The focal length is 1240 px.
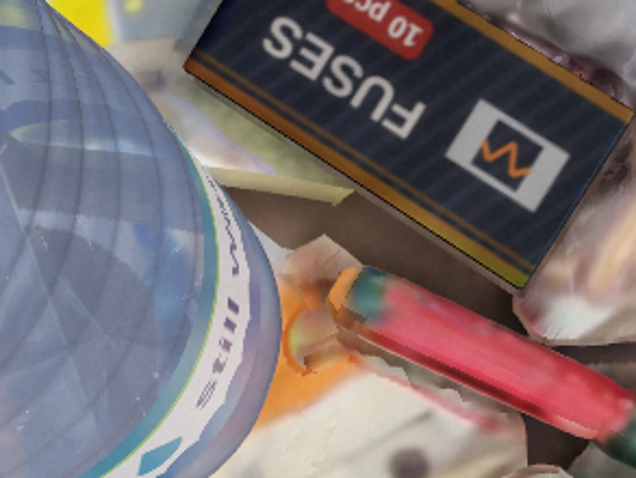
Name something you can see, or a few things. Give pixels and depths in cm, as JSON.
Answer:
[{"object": "black cardboard box", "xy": [313, 66], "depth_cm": 29.7}]

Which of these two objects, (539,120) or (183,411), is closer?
(183,411)

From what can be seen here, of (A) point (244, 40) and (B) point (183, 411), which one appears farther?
(A) point (244, 40)

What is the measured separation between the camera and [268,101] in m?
0.298

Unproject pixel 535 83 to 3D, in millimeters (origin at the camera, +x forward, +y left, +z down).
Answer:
(283, -50, -35)

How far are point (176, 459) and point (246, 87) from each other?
0.304 ft

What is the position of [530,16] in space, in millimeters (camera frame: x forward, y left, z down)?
(307, -53, -55)

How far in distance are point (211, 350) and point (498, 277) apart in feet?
0.239

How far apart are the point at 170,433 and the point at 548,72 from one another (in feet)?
0.390

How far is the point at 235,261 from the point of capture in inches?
9.90

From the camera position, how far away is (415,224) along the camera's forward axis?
0.287 metres

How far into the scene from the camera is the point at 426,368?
29.6 cm

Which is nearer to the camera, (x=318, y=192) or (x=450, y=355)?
(x=450, y=355)

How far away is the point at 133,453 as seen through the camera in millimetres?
228

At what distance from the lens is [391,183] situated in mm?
285

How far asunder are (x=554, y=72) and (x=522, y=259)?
0.145ft

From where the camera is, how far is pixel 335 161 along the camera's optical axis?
290 mm

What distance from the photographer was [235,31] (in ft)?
0.999
